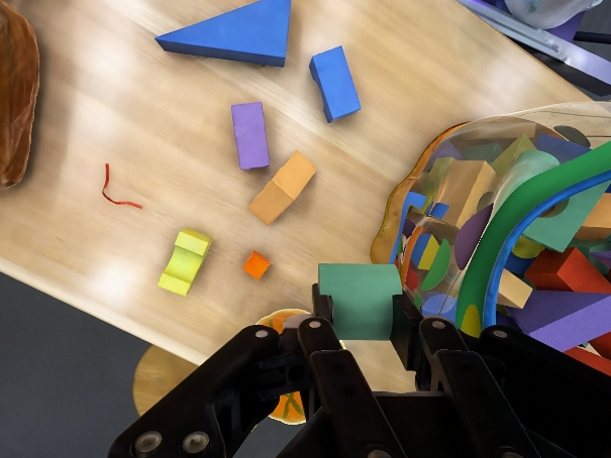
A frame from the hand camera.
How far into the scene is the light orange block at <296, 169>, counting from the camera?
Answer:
About 432 millimeters
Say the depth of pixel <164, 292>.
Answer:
About 463 millimeters
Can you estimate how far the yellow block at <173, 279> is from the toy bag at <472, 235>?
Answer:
About 336 millimeters
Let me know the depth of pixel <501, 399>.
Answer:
About 80 millimeters
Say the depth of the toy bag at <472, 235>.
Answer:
About 293 millimeters
